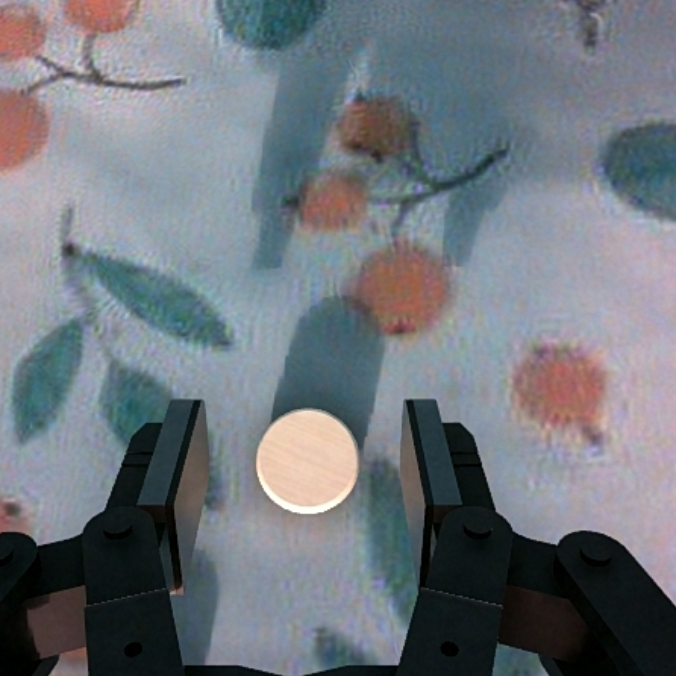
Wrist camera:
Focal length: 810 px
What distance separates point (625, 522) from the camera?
20.2 cm
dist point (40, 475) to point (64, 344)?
3.4 cm
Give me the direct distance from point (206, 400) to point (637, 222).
12.7 cm
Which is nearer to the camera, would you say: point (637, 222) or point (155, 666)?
Point (155, 666)
